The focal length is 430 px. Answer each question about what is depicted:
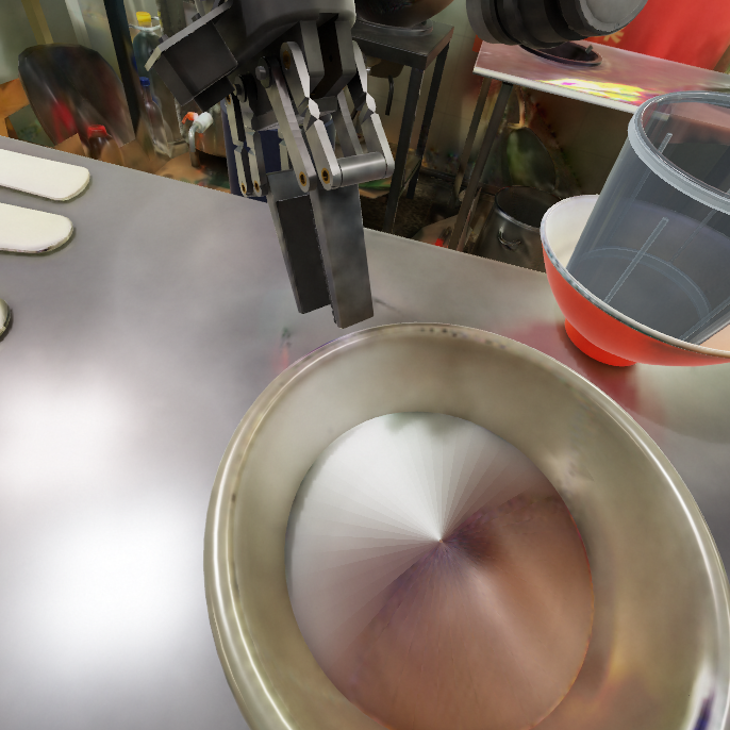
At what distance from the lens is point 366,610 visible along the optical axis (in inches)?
8.33

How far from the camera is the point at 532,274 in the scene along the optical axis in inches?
18.22

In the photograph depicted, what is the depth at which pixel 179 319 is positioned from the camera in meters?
0.354

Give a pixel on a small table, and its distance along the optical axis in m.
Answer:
(646,81), 1.285 m

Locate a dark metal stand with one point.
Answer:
(396, 48)

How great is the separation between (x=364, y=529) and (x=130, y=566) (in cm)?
13.1

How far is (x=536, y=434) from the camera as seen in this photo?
275 mm

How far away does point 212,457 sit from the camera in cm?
28.2

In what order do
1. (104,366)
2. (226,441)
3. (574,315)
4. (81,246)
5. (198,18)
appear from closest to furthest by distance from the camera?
(198,18)
(226,441)
(104,366)
(574,315)
(81,246)

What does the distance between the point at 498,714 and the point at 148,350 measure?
0.316m

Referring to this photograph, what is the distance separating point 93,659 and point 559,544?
9.87 inches

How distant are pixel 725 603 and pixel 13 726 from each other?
31.4 centimetres

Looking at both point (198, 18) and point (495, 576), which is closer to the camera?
point (198, 18)

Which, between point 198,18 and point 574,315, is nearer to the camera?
point 198,18

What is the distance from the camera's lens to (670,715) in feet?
0.543

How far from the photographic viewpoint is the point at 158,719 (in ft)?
0.651

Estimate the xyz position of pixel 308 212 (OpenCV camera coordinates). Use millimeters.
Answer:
(-31, -84, 234)

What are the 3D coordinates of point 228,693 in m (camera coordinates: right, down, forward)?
(-0.066, 0.159, 0.208)

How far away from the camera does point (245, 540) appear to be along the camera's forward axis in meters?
0.192
